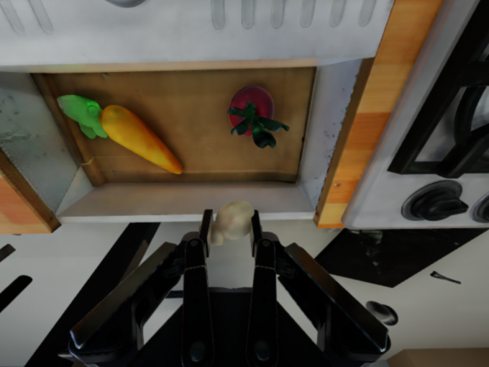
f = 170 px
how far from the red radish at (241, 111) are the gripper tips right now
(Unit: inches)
~3.5in

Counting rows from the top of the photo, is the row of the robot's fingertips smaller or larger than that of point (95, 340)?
smaller

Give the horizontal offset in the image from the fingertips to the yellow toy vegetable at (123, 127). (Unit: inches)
5.0in left

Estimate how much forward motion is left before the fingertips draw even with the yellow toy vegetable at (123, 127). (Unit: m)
~0.083m

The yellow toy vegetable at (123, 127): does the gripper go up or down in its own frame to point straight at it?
up

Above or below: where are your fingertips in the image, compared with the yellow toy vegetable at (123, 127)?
below

